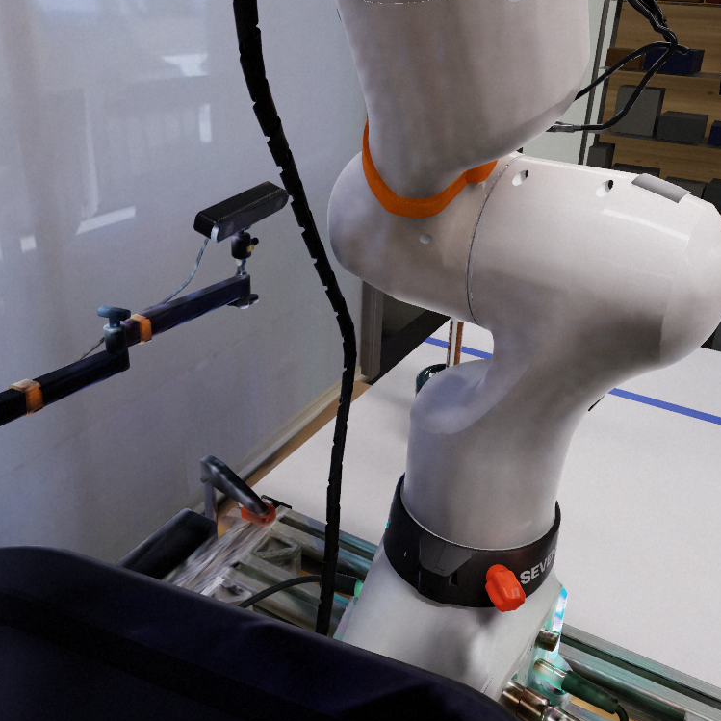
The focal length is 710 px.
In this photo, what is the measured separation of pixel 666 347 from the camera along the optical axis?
362 mm

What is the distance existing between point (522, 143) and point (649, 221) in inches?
3.26

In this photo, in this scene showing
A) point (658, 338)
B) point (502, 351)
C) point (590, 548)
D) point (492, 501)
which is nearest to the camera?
point (658, 338)

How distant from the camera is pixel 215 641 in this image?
1.217 ft

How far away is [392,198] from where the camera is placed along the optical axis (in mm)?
365

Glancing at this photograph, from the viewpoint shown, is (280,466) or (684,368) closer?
(280,466)

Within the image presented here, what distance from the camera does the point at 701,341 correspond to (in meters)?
0.37

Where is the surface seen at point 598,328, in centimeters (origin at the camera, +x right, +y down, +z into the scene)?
(12.4, -1.7, 36.8)

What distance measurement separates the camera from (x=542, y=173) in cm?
38.7

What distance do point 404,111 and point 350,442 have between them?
0.66 metres

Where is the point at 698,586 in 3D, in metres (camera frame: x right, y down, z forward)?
(0.342, 0.228, 0.729)

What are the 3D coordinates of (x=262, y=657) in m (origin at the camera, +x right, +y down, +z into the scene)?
(-0.048, 0.145, 0.361)

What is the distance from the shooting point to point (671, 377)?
44.21 inches

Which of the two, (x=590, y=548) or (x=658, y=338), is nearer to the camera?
(x=658, y=338)

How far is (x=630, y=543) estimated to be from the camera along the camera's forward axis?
0.78m

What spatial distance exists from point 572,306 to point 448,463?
0.14 meters

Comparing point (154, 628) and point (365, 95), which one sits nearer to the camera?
point (365, 95)

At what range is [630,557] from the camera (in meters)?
0.76

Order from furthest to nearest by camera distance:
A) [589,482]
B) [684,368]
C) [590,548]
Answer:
1. [684,368]
2. [589,482]
3. [590,548]

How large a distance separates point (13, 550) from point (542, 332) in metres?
0.33

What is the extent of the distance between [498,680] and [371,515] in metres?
0.35

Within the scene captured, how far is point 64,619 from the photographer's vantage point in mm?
392

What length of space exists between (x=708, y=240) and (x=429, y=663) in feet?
1.01
